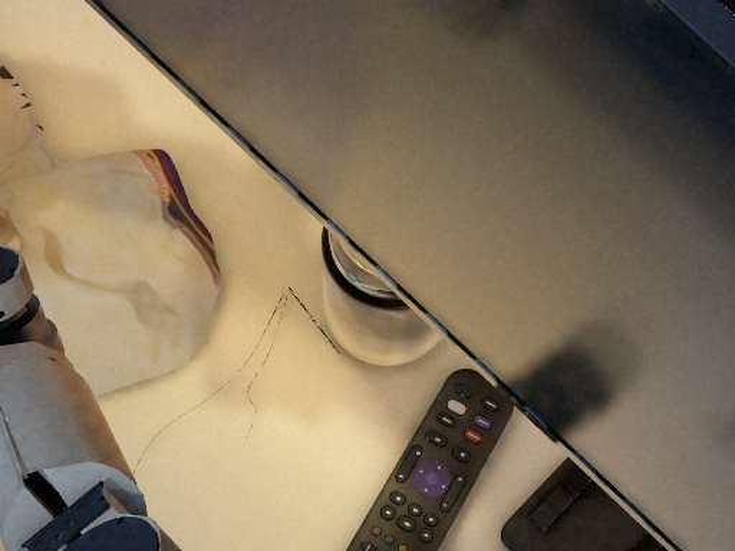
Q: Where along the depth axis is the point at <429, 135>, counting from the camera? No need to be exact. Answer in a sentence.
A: Along the camera's viewing axis, the point at <429, 135> is 4 feet out.
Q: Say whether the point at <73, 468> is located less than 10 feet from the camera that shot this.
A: yes
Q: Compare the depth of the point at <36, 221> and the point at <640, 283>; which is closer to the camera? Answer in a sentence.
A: For the point at <36, 221> versus the point at <640, 283>, closer to the camera is the point at <640, 283>.
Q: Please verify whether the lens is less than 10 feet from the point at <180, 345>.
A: yes
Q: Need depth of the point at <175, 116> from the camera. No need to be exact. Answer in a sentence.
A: The point at <175, 116> appears at a camera distance of 6 feet.
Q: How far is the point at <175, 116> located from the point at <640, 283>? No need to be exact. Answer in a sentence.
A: The distance from the point at <175, 116> to the point at <640, 283> is 3 feet.
